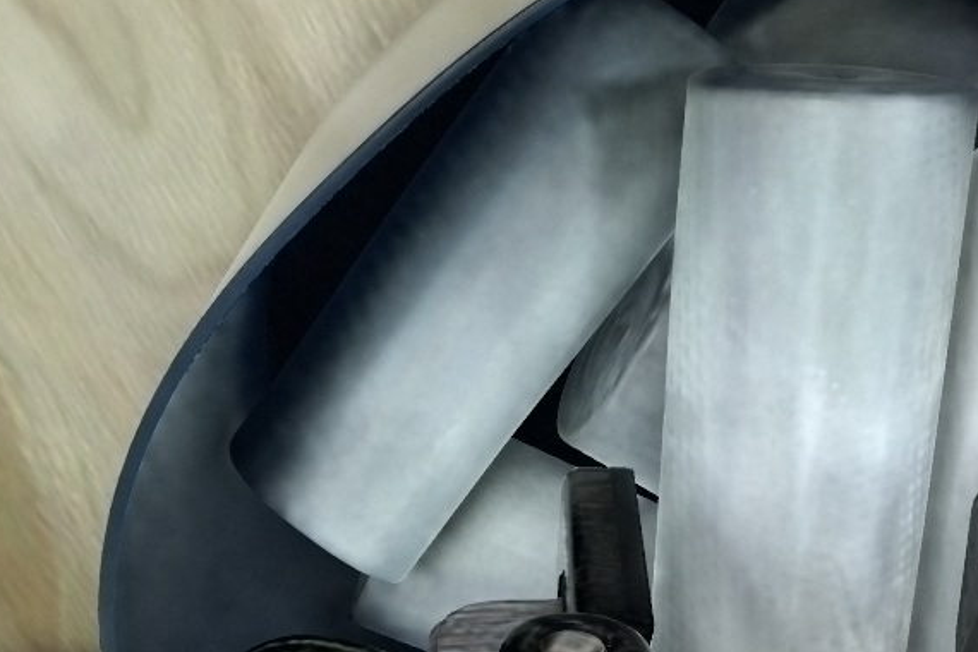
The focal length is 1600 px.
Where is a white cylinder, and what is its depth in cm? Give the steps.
Pixel: (829, 335)
Endpoints: (664, 402), (936, 425)
Apparent size = √((936 - 664)² + (425 - 402)²) = 273 px
Real size ≈ 3.1 cm
Depth = focal length × real size / apparent size = 1600 × 3.1 / 273 = 18.2 cm
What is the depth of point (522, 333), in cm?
19.9
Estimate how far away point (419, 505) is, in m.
0.201
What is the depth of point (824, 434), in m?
0.178
